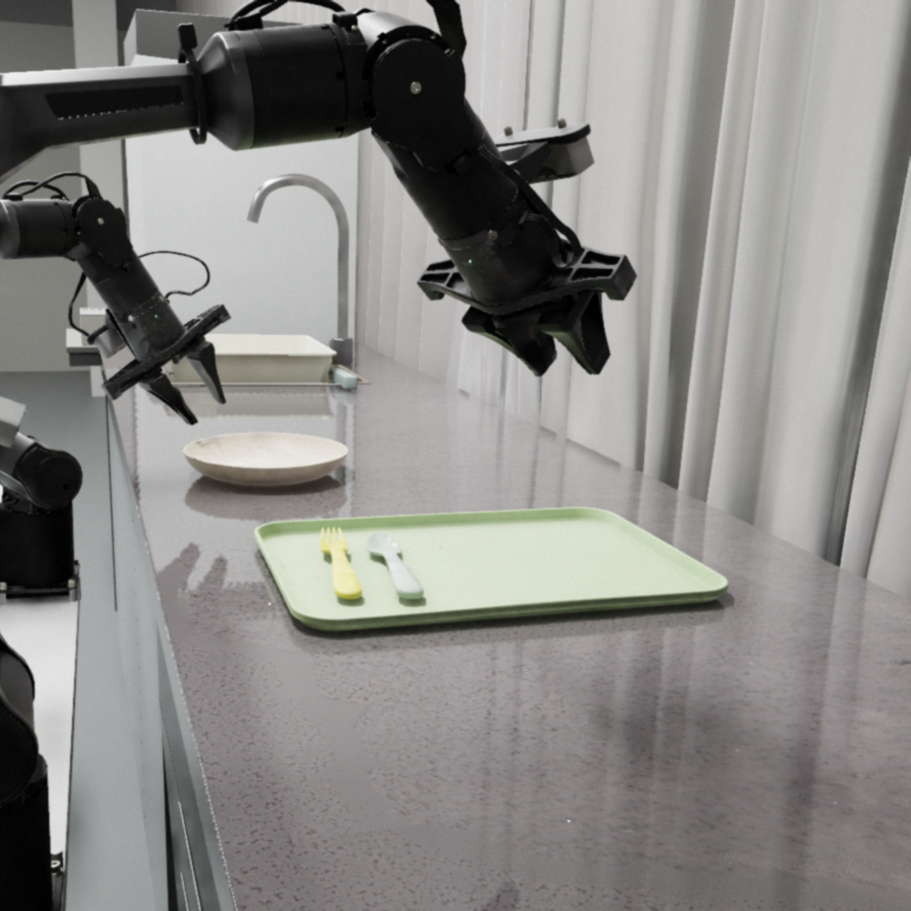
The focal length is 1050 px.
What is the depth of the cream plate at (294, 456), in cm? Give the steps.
Real size ≈ 18.1 cm
Edge pixels: (186, 458), (344, 458)
Size in the image = 344 - 186 = 158 px
Depth = focal length × real size / size in the image = 1050 × 18.1 / 158 = 120.3 cm
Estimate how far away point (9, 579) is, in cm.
111.5
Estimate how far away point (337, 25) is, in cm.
53.9
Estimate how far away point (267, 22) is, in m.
2.379
